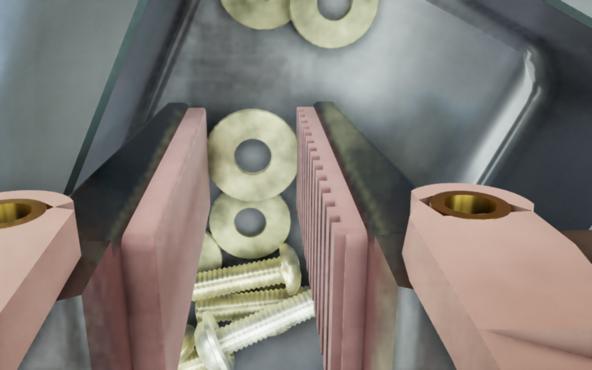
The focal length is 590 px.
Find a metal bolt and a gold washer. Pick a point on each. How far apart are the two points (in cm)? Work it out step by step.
Metal bolt: at (217, 351), depth ≈ 11.6 cm
Gold washer: at (228, 173), depth ≈ 10.9 cm
Gap in the image plane ≈ 3.5 cm
Depth gap = 11.6 - 10.9 = 0.7 cm
Straight-line distance = √(gap in the image plane² + depth gap²) = √(3.5² + 0.7²) = 3.6 cm
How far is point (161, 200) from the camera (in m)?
0.06
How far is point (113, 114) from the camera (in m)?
0.09
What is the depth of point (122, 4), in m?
0.08
